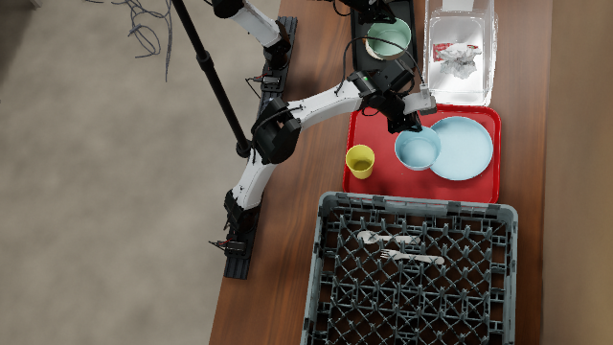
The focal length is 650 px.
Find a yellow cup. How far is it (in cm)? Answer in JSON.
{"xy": [358, 162], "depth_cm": 178.1}
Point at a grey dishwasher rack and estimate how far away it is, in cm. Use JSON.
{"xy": [509, 312], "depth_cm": 152.5}
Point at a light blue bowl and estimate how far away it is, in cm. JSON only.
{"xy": [422, 154], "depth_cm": 169.6}
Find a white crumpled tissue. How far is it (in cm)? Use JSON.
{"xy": [456, 65], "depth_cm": 181.9}
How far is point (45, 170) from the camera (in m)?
2.826
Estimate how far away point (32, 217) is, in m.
2.753
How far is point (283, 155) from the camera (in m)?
1.452
